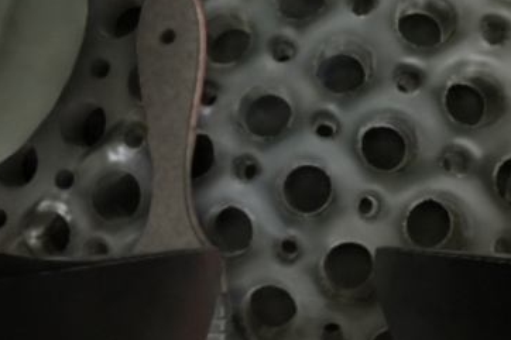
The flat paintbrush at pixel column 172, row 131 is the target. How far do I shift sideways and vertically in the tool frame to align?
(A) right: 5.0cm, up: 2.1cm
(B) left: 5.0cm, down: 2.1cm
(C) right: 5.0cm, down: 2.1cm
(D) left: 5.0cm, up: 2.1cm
(D)

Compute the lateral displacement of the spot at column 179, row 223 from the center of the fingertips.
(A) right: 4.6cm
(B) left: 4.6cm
(B)

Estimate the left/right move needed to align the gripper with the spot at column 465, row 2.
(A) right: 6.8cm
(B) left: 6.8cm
(A)

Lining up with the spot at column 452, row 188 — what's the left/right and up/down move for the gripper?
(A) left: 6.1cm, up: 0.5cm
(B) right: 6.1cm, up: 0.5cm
(B)

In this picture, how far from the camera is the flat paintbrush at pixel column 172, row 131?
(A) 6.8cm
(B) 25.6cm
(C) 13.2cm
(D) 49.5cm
(C)

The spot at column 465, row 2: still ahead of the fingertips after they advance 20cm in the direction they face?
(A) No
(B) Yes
(A)

